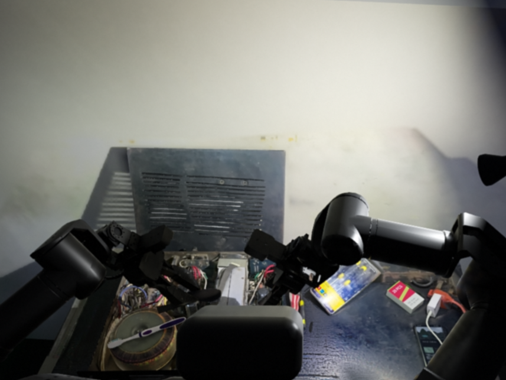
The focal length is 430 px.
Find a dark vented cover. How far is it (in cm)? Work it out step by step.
Location: (181, 163)
Opposite edges: (132, 199), (284, 201)
Apparent span = √((284 − 132)² + (201 − 199)²) = 152 px
True span ≈ 45.5 cm
Depth = focal length × true span / apparent span = 430 × 45.5 / 152 = 128.7 cm
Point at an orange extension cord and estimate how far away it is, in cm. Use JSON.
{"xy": [446, 299], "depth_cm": 124.1}
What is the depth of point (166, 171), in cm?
126.7
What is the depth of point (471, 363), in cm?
59.6
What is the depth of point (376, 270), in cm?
128.4
